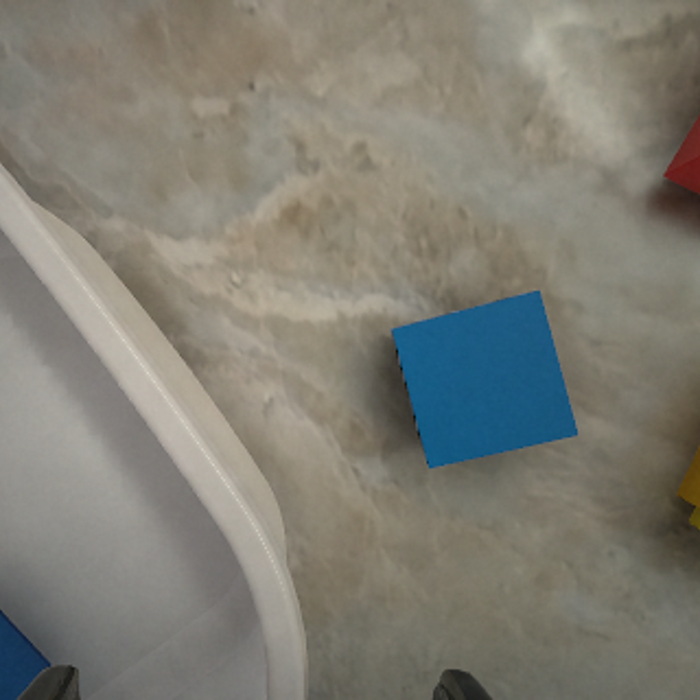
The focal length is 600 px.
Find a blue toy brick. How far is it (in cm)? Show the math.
Location: (458, 410)
Edges: (409, 401), (559, 361)
Apparent size = sqrt((559 - 409)**2 + (401 - 361)**2) = 155 px
Real size ~ 3.2 cm
Depth = focal length * real size / apparent size = 600 * 3.2 / 155 = 12.4 cm
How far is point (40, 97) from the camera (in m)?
0.17
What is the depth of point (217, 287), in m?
0.16
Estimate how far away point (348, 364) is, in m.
0.16
